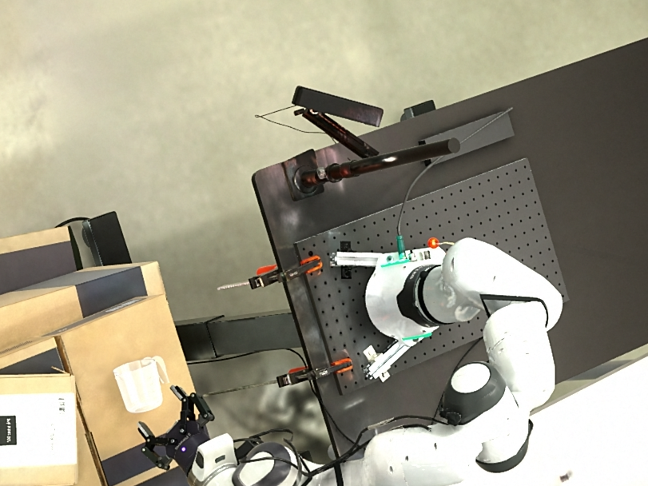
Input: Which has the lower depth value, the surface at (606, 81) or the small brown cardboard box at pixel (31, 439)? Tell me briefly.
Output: Closer: the small brown cardboard box at pixel (31, 439)
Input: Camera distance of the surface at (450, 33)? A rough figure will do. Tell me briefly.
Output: 19ft or so.
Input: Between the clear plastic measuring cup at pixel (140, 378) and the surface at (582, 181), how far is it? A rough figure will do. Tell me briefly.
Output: Close to 4ft.
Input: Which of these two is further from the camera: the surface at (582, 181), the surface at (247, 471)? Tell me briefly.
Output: the surface at (582, 181)
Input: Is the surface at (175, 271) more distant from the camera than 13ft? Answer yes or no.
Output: Yes
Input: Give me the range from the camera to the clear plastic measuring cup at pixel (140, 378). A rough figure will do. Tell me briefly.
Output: About 14ft from the camera.
